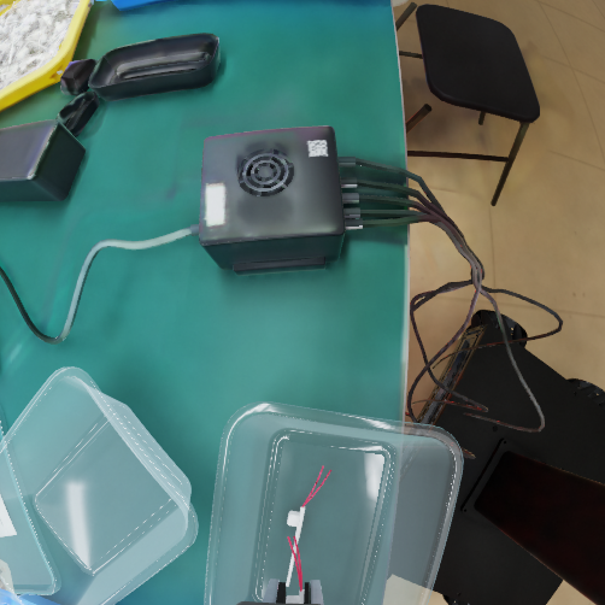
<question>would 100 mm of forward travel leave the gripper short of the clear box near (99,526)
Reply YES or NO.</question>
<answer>NO</answer>
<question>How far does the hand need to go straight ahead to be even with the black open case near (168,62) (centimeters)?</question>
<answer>6.3 cm</answer>
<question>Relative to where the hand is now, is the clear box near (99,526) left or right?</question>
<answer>left</answer>
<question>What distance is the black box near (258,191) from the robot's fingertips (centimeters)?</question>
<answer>20.5 cm</answer>
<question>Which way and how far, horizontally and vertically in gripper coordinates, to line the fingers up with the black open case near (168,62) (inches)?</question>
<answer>4.5 in to the left; 14.3 in up</answer>
